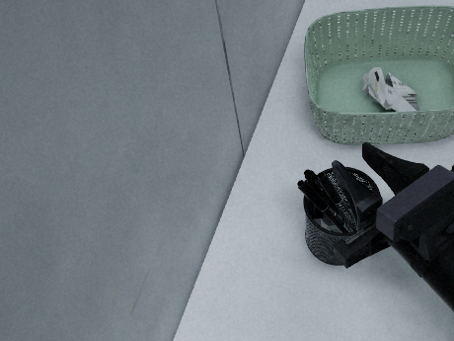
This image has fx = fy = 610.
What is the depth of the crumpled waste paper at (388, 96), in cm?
79.3
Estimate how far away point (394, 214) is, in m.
0.469
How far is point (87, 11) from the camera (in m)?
0.366
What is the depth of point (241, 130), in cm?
78.1
